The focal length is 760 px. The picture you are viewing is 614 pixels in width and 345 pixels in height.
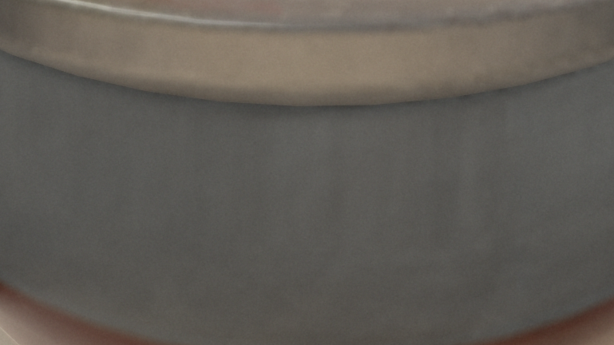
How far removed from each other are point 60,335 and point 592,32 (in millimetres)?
29

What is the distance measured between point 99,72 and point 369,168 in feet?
0.03

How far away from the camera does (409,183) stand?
2.9 centimetres

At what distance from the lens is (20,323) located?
4.1 centimetres

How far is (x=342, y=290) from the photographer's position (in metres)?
0.03

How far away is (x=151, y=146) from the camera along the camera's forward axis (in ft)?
0.09

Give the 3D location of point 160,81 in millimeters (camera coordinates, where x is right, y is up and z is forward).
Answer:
(-5, 3, 25)

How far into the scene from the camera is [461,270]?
0.03 meters

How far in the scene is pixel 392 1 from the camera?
0.075 feet

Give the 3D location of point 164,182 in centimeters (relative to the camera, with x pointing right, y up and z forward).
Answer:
(-0.5, 0.0, 2.9)

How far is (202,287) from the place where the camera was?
0.104 ft

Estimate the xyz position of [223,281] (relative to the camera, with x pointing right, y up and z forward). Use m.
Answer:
(-0.003, -0.004, 0.031)

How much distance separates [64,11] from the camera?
23 millimetres

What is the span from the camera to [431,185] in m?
0.03
